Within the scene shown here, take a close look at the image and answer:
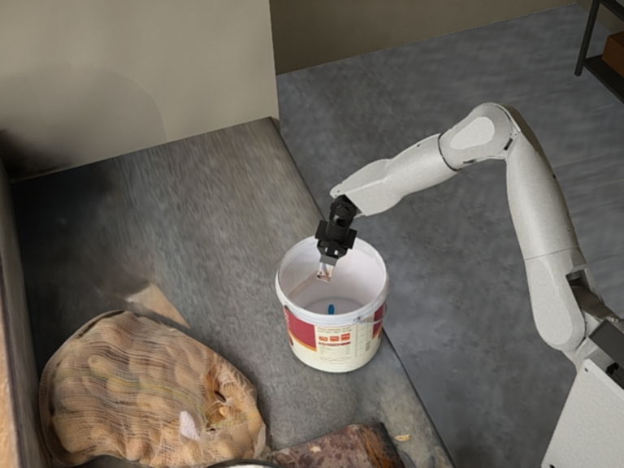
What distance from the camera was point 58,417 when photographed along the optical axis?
198.1 cm

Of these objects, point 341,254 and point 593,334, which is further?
point 341,254

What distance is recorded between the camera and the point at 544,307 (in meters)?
1.569

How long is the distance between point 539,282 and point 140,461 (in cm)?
114.6

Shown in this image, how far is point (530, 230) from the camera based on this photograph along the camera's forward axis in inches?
61.77

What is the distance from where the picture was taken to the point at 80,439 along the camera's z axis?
77.81 inches

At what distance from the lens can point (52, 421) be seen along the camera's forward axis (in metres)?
1.982

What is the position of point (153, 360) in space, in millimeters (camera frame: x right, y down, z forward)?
(-440, 351, 2142)

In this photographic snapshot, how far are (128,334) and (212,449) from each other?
1.369 feet

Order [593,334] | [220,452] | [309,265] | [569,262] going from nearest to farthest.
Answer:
[593,334]
[569,262]
[220,452]
[309,265]

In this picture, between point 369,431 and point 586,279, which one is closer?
point 586,279

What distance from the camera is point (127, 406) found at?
6.705 ft

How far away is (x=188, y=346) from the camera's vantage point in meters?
2.200

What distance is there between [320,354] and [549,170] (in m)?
0.887

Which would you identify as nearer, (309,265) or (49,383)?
(49,383)

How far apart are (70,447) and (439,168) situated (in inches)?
46.13

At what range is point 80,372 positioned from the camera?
2.052m

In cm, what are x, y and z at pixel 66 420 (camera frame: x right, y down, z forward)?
(-63.1, 47.9, 197.7)

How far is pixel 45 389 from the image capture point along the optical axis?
2.036m

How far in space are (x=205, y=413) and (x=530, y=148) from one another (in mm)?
1107

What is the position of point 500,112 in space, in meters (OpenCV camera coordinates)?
(0.394, -0.253, 1.605)

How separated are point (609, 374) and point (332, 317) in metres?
0.820

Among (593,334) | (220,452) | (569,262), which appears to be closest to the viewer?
(593,334)
